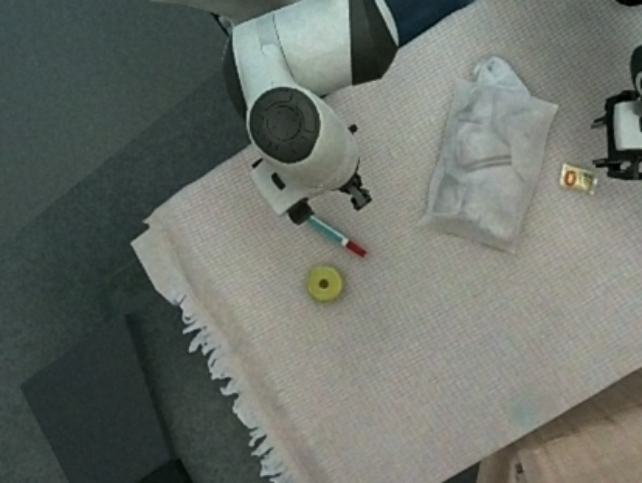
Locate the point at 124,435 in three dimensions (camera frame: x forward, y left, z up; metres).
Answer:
(2.077, 0.588, -0.586)

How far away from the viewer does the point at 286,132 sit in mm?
648

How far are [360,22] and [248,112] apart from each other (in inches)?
5.57

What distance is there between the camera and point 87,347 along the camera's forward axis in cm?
211.4

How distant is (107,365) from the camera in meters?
2.10

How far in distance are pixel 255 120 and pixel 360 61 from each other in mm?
126

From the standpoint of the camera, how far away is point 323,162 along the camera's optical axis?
680mm

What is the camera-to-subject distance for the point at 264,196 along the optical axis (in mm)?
808

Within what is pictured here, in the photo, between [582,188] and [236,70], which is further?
[582,188]

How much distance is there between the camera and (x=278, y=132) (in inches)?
25.54

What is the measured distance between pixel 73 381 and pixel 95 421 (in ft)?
0.46

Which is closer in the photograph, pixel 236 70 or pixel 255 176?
pixel 236 70

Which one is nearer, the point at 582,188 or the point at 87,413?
the point at 582,188

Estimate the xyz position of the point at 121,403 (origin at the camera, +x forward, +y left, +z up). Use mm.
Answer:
(2083, 597, -488)

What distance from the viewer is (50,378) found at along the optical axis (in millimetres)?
2135

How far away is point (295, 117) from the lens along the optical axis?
25.36 inches

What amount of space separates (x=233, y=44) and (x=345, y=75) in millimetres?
116

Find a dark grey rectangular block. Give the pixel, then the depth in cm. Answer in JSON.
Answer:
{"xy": [106, 415], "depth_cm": 209.2}

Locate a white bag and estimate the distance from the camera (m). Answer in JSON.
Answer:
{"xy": [484, 205], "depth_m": 1.139}
